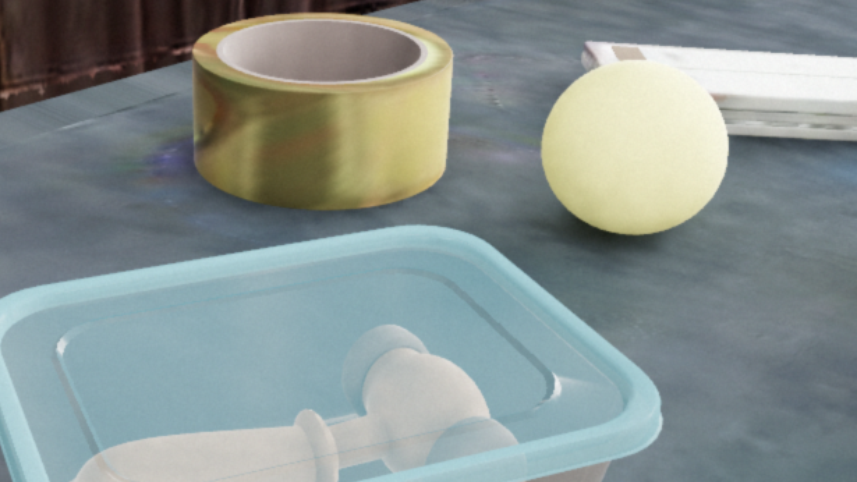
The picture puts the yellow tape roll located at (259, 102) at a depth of 0.549 m.
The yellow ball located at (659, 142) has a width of 0.072 m.
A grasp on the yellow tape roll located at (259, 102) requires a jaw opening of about 0.113 m.
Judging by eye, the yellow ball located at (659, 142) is 0.498 m from the camera.
